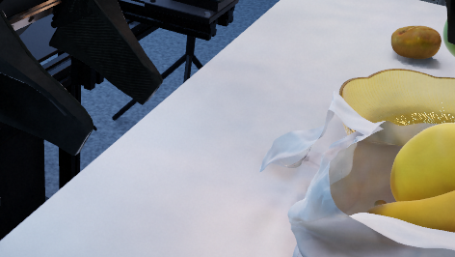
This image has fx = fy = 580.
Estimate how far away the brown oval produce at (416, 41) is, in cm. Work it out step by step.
Physical span ≈ 4.6 cm
Edges: (416, 26), (416, 58)
Span in pixels = 58 − 26 = 32 px
Distance = focal length × physical span ÷ span in pixels = 580 × 4.6 ÷ 32 = 83.4 cm
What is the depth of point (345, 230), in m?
0.37
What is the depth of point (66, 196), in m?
0.51
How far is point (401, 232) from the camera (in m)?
0.32
